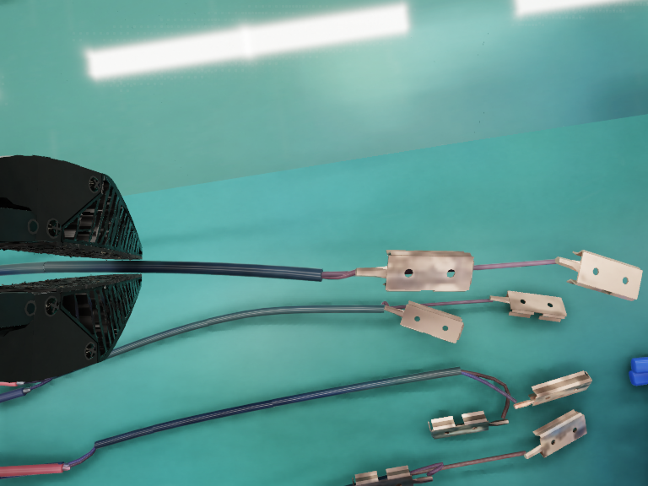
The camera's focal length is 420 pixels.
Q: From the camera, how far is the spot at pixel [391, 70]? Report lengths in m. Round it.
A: Approximately 0.31m
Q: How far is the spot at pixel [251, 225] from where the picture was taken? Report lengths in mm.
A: Approximately 303mm
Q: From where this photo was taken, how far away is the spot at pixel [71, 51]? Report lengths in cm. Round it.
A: Approximately 32cm
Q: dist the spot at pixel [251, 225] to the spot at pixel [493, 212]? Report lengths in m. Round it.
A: Approximately 0.17m
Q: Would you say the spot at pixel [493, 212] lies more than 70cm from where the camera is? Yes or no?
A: No
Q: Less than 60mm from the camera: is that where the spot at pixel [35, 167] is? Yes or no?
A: No
